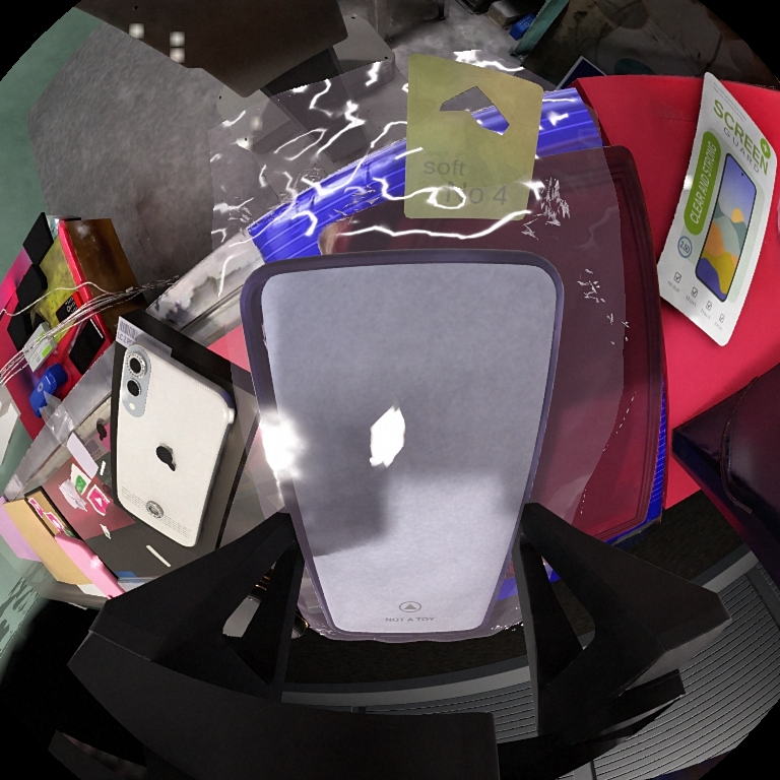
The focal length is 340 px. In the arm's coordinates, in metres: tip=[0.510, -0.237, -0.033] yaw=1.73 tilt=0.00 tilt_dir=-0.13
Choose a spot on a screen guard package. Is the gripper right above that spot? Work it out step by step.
Screen guard package: at (722, 205)
Going straight down, the gripper lands at: (407, 452)
Gap right in the picture ≈ 0.188 m
Gap up in the picture ≈ 0.128 m
Picture right, in the arm's axes = (cos(yaw), sin(yaw)) = (cos(1.73), sin(1.73)) = (-0.159, 0.987)
Picture up, in the arm's axes = (-sin(yaw), cos(yaw)) = (-0.987, -0.159)
Move = gap right * picture right + gap up * picture up = 0.188 * (-0.159, 0.987) + 0.128 * (-0.987, -0.159) = (-0.156, 0.165) m
Goal = tip + move = (0.510, -0.237) + (-0.156, 0.165) = (0.354, -0.072) m
Distance to move = sqrt((-0.156)^2 + 0.165^2) = 0.227 m
Lined up (within 0.02 m)? 0.227 >= 0.02, so no
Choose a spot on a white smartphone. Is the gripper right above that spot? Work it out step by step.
White smartphone: at (186, 410)
Going straight down, the gripper lands at: (407, 452)
Gap right in the picture ≈ -0.112 m
Gap up in the picture ≈ 0.014 m
Picture right, in the arm's axes = (cos(yaw), sin(yaw)) = (cos(1.73), sin(1.73)) = (-0.159, 0.987)
Picture up, in the arm's axes = (-sin(yaw), cos(yaw)) = (-0.987, -0.159)
Move = gap right * picture right + gap up * picture up = -0.112 * (-0.159, 0.987) + 0.014 * (-0.987, -0.159) = (0.004, -0.113) m
Goal = tip + move = (0.510, -0.237) + (0.004, -0.113) = (0.514, -0.350) m
Distance to move = sqrt(0.004^2 + (-0.113)^2) = 0.113 m
Lined up (within 0.02 m)? 0.113 >= 0.02, so no
